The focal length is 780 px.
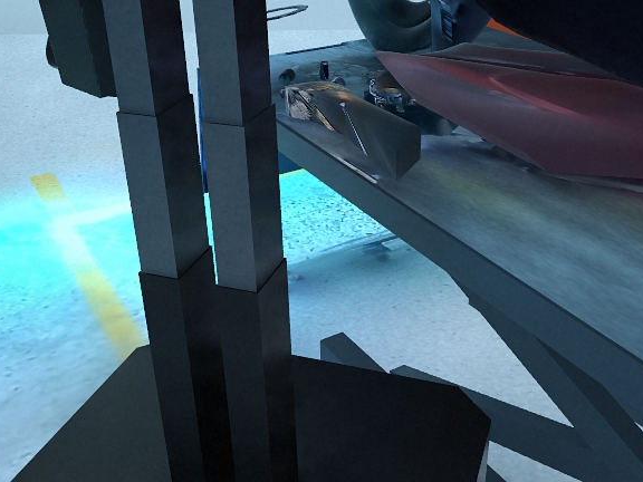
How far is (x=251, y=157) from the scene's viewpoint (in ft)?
2.527

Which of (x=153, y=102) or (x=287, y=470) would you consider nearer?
(x=153, y=102)

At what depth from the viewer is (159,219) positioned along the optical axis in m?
0.832

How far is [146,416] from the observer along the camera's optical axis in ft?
3.898

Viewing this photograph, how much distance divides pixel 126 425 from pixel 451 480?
0.483 meters

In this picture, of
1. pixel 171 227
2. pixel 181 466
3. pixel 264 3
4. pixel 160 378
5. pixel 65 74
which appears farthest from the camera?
pixel 65 74

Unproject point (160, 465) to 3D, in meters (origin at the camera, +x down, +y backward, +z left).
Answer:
(0.313, -1.097, 0.224)

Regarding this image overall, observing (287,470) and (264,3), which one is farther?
(287,470)

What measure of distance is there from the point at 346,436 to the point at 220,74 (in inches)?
24.11

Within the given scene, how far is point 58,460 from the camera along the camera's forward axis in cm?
111.4

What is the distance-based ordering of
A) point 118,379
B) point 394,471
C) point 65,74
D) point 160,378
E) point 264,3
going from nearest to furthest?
point 264,3 → point 160,378 → point 394,471 → point 65,74 → point 118,379

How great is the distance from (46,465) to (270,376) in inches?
16.27

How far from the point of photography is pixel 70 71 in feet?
3.724

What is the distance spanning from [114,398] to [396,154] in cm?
58.9

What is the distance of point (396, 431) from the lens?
1.141m

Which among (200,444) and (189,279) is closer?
(189,279)

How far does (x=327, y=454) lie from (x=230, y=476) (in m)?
0.138

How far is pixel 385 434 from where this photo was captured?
113.6 cm

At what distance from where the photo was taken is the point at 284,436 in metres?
0.978

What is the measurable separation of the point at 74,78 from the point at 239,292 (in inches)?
19.80

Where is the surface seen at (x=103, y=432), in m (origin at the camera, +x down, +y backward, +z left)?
(0.281, -1.161, 0.319)

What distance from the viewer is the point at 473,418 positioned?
1158 millimetres

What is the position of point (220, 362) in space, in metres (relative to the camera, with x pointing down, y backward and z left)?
(0.153, -0.994, 0.128)
